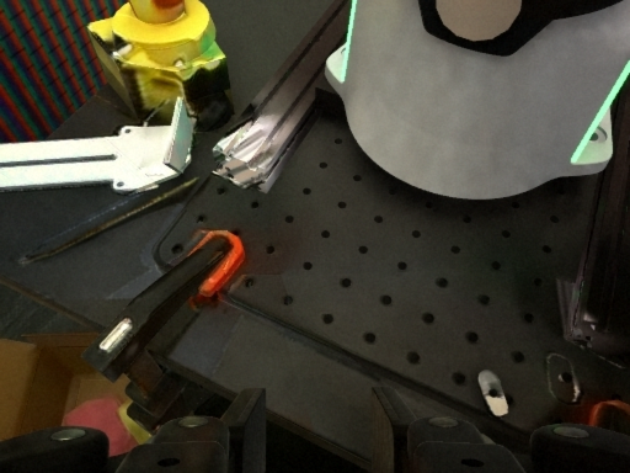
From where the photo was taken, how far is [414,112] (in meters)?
0.26

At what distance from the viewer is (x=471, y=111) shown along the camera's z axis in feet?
0.79

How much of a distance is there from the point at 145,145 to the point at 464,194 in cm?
22.4

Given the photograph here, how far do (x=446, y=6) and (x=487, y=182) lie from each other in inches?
4.03

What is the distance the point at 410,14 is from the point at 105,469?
222 millimetres

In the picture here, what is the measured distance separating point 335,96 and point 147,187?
143 mm

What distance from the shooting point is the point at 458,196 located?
27.9cm

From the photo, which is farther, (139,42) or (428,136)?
(139,42)

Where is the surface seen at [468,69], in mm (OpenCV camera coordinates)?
(71, -77, 227)

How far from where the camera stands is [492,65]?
22.2 centimetres

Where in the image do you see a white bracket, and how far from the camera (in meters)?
[164, 148], 0.353 meters

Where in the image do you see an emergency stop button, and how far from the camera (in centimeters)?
(133, 62), 33.0 centimeters

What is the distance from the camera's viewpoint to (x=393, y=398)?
4.37 inches

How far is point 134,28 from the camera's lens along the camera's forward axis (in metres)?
0.33

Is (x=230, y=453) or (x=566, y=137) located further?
(x=566, y=137)

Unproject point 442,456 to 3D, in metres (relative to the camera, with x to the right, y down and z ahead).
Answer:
(0.014, 0.025, 0.055)

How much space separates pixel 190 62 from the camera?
333 millimetres

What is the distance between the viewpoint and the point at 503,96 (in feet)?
0.77

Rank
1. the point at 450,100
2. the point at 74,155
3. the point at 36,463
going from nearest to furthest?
the point at 36,463, the point at 450,100, the point at 74,155
